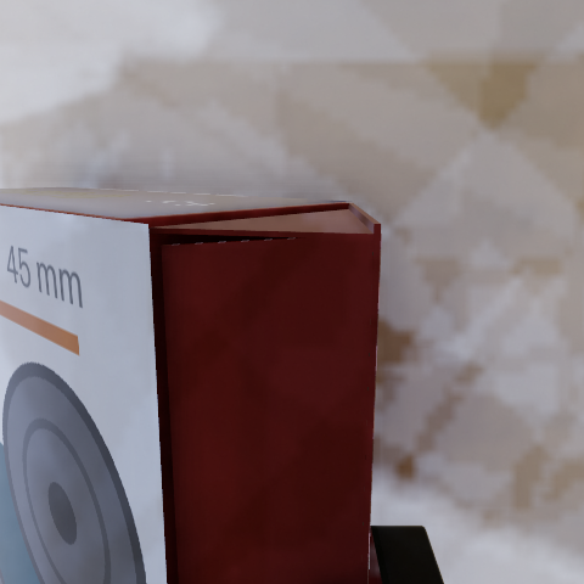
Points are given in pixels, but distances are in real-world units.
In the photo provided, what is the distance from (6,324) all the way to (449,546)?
0.349ft

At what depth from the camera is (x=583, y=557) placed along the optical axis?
112 mm

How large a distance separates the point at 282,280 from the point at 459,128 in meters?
0.065

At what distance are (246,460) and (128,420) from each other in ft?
0.047

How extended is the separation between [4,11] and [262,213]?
0.434ft

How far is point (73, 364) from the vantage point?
0.071 m

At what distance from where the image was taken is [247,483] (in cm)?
6.3

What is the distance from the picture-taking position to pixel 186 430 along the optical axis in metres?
0.064

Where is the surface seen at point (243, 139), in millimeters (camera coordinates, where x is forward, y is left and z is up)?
(125, 11, 37)

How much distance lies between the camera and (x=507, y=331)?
10.8 centimetres

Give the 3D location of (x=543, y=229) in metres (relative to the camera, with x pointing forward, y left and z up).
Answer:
(0.100, -0.048, 0.012)

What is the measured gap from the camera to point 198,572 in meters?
0.068

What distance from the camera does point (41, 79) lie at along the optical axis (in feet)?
0.496

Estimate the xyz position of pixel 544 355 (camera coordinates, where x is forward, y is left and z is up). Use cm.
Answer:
(10.6, -5.0, -1.2)

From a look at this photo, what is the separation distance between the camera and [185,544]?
68 millimetres

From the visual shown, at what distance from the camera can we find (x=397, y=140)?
10.8cm

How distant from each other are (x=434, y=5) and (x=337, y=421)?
83 mm
